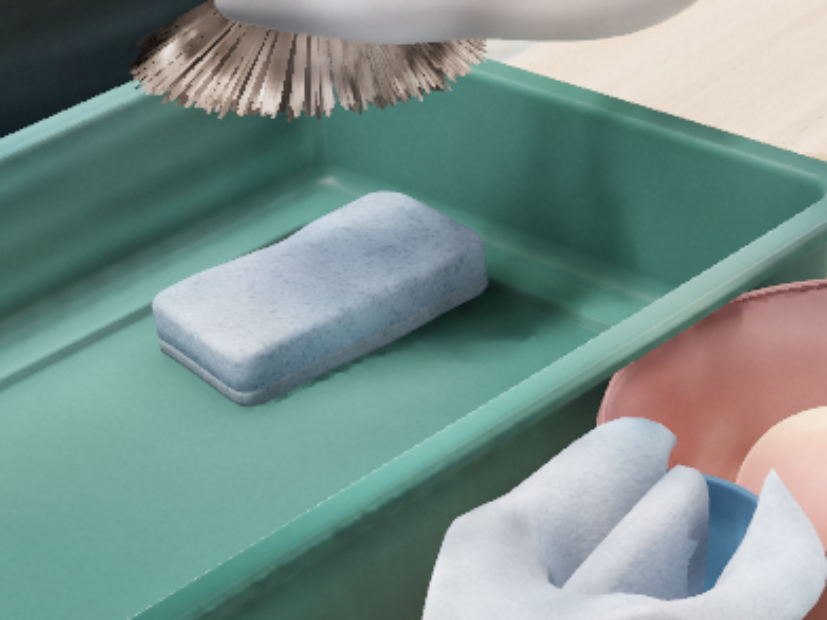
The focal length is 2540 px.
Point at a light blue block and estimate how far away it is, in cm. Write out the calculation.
Position in the image: (229, 343)
Opposite edges: (178, 362), (469, 228)
Size in pixels = sqrt((469 - 178)**2 + (362 - 228)**2) = 320 px
Real size ~ 11.3 cm
Depth = focal length * real size / size in pixels = 2540 * 11.3 / 320 = 89.7 cm
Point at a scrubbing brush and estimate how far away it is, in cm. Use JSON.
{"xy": [394, 22], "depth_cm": 79.2}
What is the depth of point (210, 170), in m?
0.940
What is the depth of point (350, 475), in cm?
79.9
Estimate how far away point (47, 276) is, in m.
0.897
